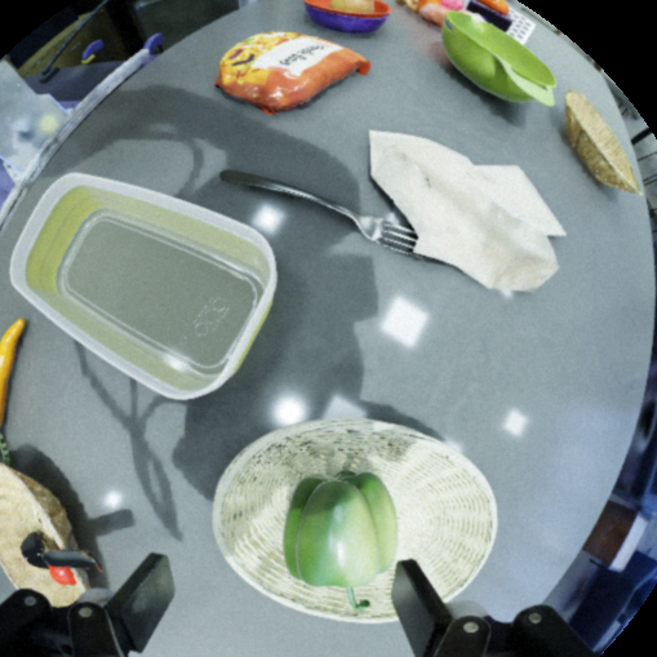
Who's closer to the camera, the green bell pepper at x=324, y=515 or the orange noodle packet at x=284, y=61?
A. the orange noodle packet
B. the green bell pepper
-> B.
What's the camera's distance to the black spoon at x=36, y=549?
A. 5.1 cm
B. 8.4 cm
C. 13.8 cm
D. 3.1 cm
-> C.
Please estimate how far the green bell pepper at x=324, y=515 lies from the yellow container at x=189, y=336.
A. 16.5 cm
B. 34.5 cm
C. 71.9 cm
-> A.
